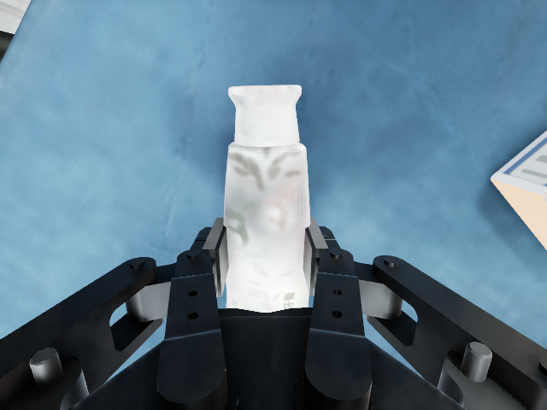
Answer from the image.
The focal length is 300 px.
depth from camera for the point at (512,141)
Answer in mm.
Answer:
Maybe 180 mm.
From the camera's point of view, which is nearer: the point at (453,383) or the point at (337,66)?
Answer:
The point at (453,383) is closer to the camera.
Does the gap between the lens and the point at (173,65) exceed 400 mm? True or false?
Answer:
False
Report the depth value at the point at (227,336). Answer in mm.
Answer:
Its depth is about 73 mm.
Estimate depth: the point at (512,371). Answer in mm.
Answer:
The camera is 64 mm from the point at (512,371).
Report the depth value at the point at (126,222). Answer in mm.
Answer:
Maybe 190 mm.
